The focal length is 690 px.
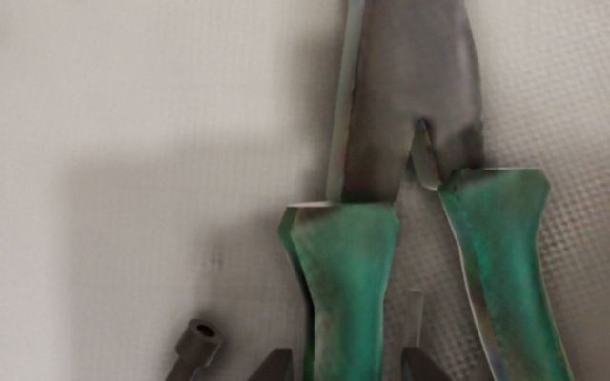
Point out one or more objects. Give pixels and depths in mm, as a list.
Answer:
- small dark screw (194, 355): 129 mm
- teal handled pliers (405, 108): 107 mm

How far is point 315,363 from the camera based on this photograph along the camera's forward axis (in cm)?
10.3

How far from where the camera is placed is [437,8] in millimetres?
108

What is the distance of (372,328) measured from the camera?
0.10 metres

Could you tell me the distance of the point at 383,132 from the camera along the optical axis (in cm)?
10.6

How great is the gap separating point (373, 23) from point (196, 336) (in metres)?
0.07

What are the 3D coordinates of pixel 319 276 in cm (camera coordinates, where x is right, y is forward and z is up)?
(0.2, 10.1, -1.3)

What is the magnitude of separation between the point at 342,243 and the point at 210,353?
0.04 m

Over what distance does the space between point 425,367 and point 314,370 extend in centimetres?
1.6

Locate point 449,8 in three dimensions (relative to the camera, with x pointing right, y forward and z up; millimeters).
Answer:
(23, 109, 29)

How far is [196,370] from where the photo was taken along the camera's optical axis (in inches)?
5.24

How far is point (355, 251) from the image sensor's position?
0.331ft

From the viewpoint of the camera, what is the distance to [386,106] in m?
0.11

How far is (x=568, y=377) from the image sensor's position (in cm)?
11.2

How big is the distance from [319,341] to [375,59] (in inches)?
1.71
